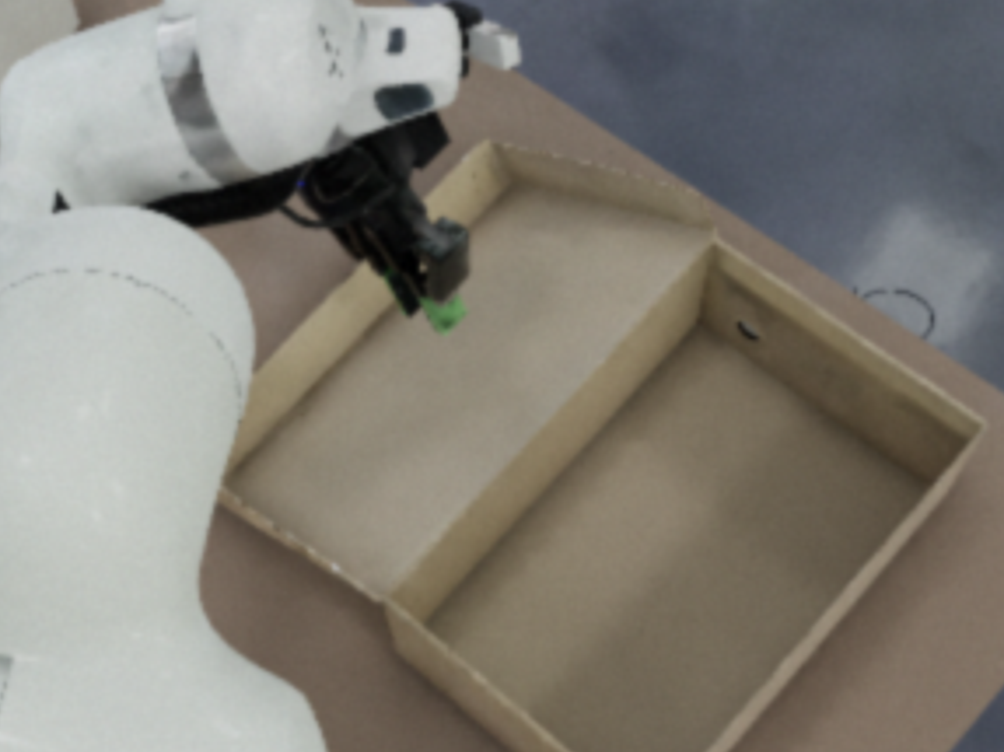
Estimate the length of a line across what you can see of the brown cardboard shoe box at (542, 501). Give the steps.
Physical span: about 34.4 cm
Opposite edges: (407, 660), (748, 259)
Apparent span = sqrt((748 - 407)^2 + (660 - 259)^2) = 526 px
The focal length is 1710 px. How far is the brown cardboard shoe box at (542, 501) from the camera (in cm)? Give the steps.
Depth = focal length * physical span / apparent span = 1710 * 34.4 / 526 = 111.8 cm
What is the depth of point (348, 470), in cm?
115.6
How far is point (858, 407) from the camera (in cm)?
113.9
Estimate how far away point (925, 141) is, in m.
2.22
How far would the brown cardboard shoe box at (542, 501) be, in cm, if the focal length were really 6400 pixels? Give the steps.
Depth = focal length * physical span / apparent span = 6400 * 34.4 / 526 = 418.6 cm
